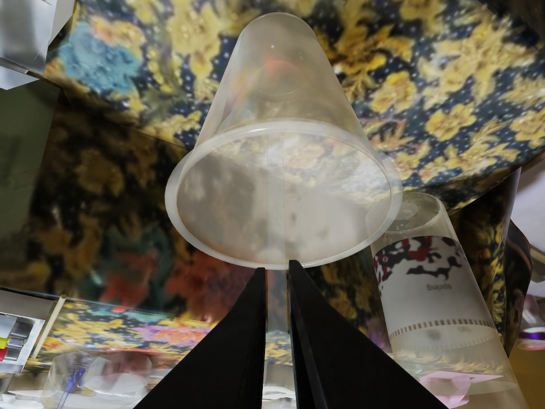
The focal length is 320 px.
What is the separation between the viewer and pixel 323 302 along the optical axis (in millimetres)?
77

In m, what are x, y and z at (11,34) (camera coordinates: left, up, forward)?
(0.125, 0.081, 0.152)

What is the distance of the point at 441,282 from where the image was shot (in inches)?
8.87

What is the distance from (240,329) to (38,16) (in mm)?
169

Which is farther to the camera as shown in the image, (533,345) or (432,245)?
(533,345)

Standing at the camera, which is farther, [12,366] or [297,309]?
[12,366]

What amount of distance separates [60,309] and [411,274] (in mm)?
229

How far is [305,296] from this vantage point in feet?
0.26

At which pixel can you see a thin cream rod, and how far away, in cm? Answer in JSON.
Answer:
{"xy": [58, 307], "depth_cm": 17.4}

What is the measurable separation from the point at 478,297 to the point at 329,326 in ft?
0.69

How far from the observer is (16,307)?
0.16m

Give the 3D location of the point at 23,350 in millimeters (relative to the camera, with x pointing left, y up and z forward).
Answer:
(182, -107, 232)

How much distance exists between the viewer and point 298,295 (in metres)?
0.08

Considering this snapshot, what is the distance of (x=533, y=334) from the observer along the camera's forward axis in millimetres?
862

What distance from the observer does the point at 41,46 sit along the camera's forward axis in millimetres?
154

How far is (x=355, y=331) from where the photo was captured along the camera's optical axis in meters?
0.06

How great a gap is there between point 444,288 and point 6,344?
281 millimetres

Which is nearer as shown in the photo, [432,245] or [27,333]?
[27,333]
